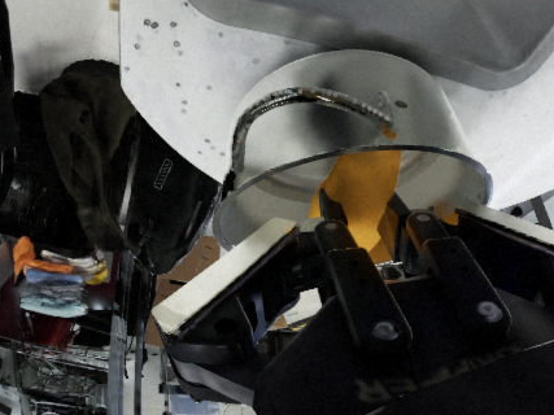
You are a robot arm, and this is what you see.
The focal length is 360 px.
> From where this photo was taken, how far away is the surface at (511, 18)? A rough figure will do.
about 15 cm
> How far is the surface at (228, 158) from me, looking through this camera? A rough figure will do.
about 15 cm
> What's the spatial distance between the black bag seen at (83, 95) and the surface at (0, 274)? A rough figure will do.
about 54 cm
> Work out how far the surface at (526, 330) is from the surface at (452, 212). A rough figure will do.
about 12 cm
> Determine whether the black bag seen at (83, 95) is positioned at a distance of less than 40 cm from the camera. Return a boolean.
false
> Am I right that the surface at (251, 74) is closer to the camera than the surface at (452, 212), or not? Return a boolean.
true
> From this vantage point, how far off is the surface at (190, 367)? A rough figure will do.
about 8 cm
